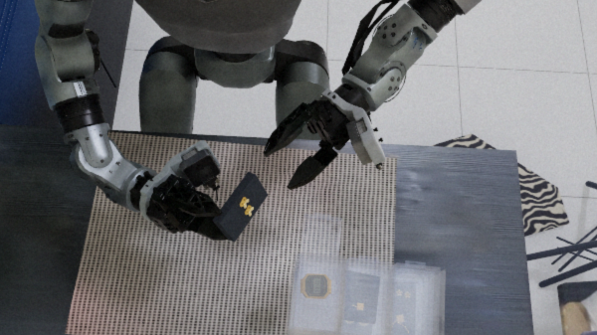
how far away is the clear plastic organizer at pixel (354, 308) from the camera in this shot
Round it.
That's 0.69 meters.
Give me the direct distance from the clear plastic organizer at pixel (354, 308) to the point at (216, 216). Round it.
approx 0.20 meters
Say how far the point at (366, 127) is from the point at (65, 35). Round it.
The distance is about 0.39 meters.
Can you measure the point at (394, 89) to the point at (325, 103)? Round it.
About 0.09 meters, straight-line.
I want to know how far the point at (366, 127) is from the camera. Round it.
The point at (366, 127) sits about 0.67 meters away.
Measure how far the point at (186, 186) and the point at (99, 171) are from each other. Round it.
My estimate is 0.12 meters.
